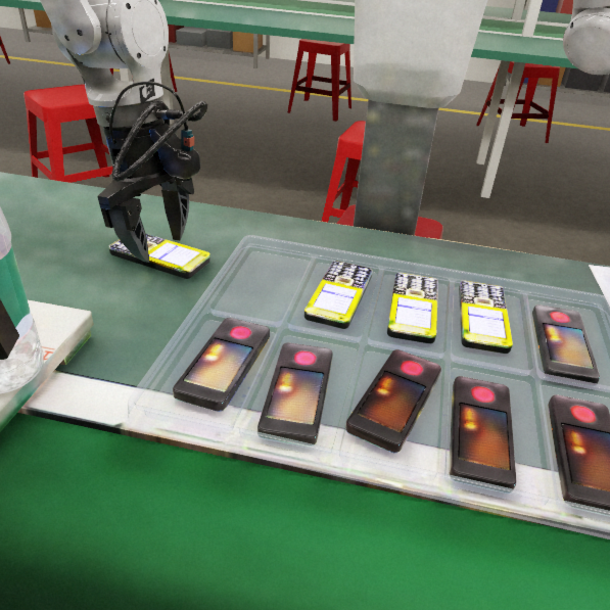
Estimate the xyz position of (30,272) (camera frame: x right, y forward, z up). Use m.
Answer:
(-0.343, 0.706, 0.041)

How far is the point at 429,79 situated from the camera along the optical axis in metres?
0.736

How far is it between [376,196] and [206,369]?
43.6 cm

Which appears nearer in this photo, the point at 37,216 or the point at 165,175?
the point at 165,175

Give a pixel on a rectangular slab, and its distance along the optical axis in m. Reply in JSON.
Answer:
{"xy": [591, 449], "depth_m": 0.497}

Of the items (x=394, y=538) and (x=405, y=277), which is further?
(x=405, y=277)

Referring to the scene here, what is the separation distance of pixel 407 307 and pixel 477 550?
0.970 ft

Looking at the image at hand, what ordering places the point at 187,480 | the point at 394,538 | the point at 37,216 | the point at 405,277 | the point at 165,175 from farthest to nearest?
the point at 37,216 → the point at 405,277 → the point at 165,175 → the point at 187,480 → the point at 394,538

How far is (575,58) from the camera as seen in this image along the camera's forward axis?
83.6 centimetres

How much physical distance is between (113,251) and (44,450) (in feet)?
1.040

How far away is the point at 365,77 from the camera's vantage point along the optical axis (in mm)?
757

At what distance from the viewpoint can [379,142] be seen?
81.5cm

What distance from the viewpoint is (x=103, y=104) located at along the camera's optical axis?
1.985 feet

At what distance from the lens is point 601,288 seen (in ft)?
2.450

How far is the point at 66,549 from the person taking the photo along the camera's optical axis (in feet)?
1.379

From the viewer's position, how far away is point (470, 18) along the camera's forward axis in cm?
69.2

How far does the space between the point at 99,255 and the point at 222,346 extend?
0.885ft

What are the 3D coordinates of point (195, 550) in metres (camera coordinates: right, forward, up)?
(-0.083, 0.425, -0.186)
